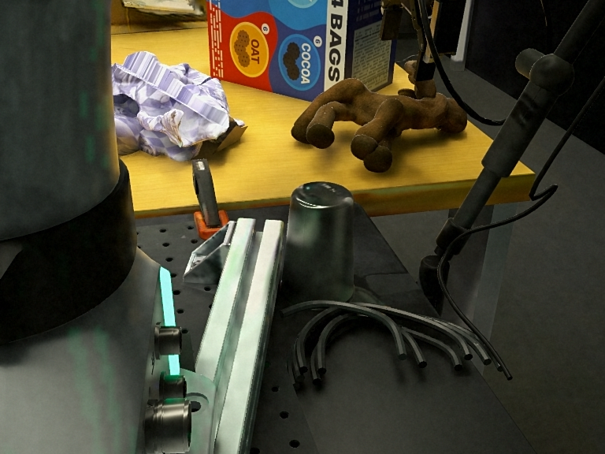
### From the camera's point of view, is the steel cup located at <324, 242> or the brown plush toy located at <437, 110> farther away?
The brown plush toy.

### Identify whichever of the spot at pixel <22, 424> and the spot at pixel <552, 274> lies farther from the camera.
The spot at pixel <552, 274>.

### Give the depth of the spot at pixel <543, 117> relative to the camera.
564 mm.

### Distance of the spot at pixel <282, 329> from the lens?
561 mm.

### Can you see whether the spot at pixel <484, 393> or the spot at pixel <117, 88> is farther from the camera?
The spot at pixel <117, 88>.

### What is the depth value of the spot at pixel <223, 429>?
397 mm.

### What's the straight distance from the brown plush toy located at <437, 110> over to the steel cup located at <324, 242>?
389 mm.

